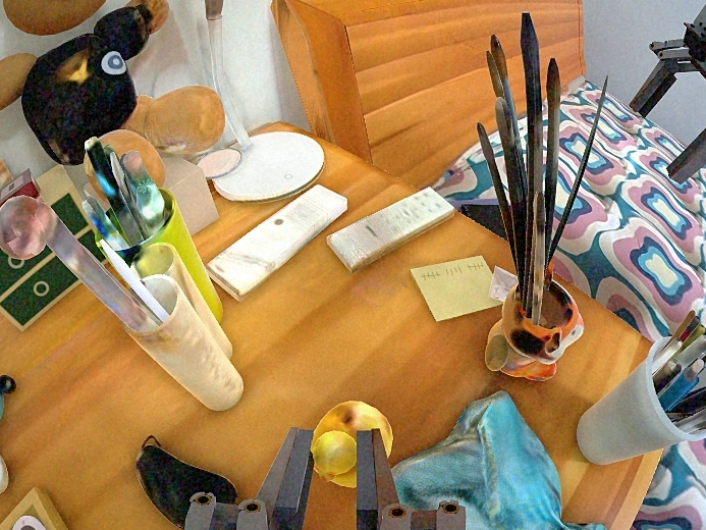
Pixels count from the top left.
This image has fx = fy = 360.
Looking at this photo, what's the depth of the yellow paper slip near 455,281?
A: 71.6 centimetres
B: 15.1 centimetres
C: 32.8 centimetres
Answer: C
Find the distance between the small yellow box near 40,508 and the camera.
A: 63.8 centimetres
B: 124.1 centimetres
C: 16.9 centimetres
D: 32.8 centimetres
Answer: C
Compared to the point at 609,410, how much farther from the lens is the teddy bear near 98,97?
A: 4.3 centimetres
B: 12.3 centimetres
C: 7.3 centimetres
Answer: C
